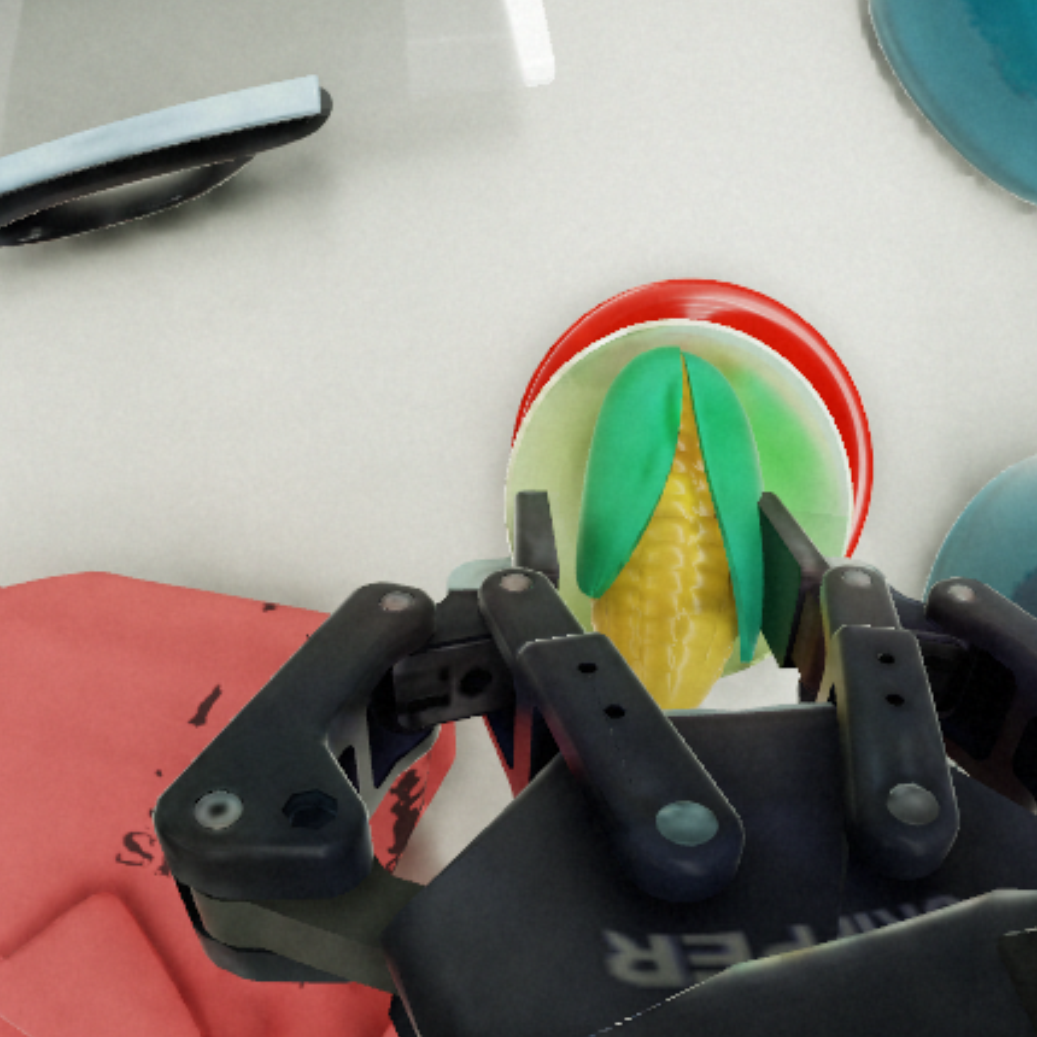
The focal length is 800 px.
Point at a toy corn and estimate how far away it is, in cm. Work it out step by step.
Location: (681, 546)
Opposite edges: (579, 526), (759, 526)
Apparent span = 759 - 579 = 180 px
Real span ≈ 3.7 cm
Distance from the camera = focal length · real span / apparent span = 800 · 3.7 / 180 = 16.4 cm
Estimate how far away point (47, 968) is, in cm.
14.7
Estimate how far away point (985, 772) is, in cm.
10.5
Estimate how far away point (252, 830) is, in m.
0.075
